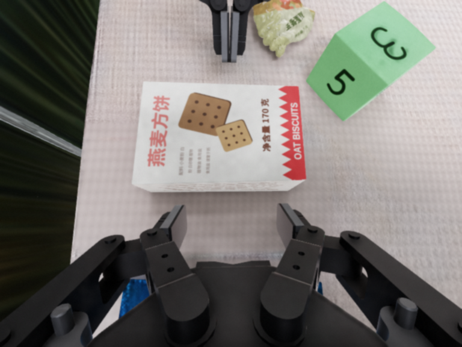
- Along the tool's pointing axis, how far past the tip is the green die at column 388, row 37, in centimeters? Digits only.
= 7.0
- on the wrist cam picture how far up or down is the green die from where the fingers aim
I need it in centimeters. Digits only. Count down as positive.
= -14.6
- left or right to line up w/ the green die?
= right
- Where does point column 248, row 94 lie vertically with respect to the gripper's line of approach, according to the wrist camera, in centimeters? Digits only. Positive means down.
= -9.5
